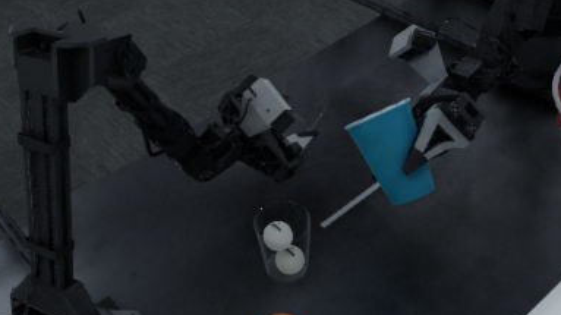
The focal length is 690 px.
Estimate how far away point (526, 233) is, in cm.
94.9
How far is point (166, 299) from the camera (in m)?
0.932
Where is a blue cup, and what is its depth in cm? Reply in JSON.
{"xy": [381, 144], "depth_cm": 84.4}
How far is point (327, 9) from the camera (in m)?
2.865
